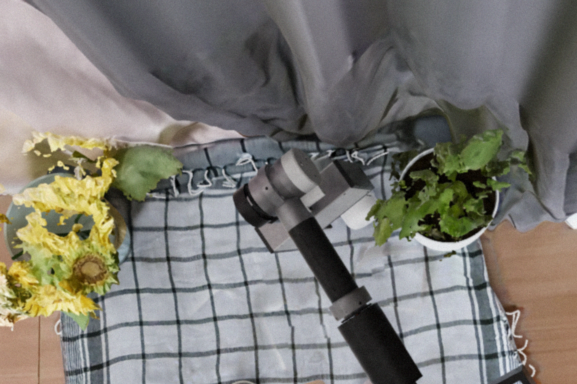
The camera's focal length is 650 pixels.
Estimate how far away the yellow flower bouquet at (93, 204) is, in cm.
95.2
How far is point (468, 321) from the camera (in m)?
1.05
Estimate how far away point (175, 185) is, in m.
1.11
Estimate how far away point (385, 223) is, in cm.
95.5
